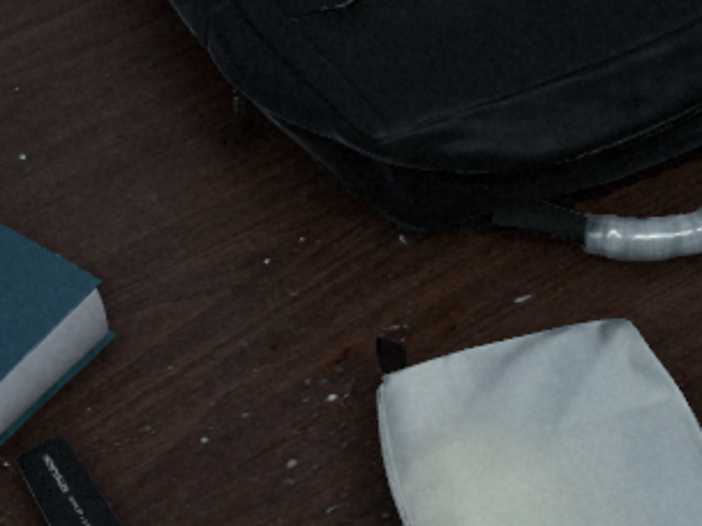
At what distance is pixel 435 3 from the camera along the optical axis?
967 millimetres

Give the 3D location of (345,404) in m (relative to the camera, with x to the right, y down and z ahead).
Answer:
(-0.003, 0.064, 0.901)

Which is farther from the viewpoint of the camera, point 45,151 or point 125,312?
point 45,151

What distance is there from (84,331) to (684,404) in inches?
10.77

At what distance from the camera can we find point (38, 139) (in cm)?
103.0

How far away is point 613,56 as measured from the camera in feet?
3.049

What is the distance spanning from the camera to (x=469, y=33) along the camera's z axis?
3.080ft

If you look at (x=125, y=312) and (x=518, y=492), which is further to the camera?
(x=125, y=312)

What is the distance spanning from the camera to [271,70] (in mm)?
936

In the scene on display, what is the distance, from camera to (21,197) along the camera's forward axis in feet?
3.288

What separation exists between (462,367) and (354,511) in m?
0.079

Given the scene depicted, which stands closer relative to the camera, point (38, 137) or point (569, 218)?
point (569, 218)

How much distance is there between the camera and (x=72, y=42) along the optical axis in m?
1.081

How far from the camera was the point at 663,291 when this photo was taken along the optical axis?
937 millimetres

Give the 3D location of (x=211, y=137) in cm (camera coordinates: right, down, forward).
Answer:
(-7.2, -6.5, 102.4)

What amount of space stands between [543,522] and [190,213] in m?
0.279

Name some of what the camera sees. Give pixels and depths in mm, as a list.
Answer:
- black highlighter (88, 508): 852 mm

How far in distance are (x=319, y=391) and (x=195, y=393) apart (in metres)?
0.057
